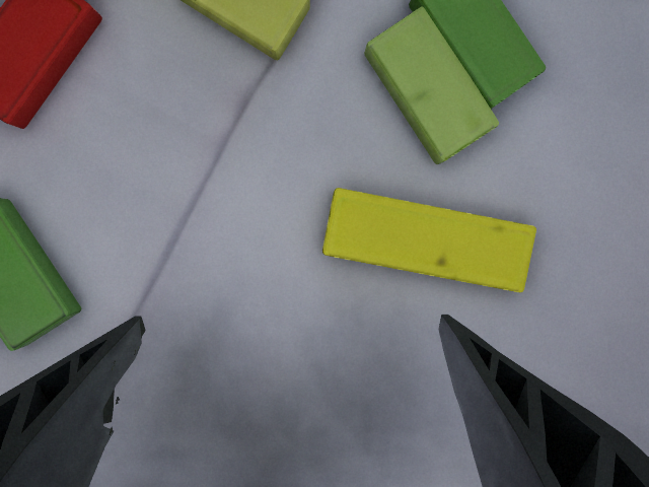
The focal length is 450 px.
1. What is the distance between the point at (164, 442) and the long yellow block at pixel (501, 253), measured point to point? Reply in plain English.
Best guess: 176 mm.
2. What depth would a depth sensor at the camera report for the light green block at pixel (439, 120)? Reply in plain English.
193 mm or so.
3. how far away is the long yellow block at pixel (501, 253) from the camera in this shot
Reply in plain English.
About 196 mm from the camera.
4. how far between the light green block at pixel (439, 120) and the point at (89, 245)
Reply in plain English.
Roughly 167 mm.
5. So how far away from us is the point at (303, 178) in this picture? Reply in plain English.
205 mm or so.
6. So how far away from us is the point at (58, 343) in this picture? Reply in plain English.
I'd estimate 205 mm.
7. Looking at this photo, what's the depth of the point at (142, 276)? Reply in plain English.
Roughly 205 mm.
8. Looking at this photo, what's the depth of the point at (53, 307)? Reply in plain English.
It's about 193 mm away.
